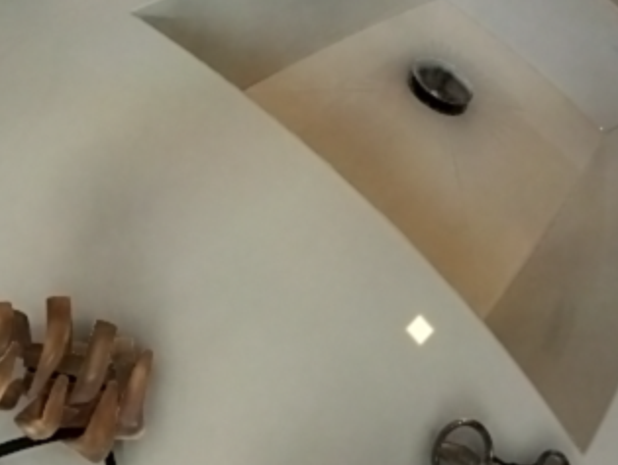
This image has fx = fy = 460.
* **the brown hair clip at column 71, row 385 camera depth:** 12 centimeters.
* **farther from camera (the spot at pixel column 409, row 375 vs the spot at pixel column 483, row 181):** The spot at pixel column 483, row 181.
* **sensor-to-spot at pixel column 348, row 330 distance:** 17 centimeters.
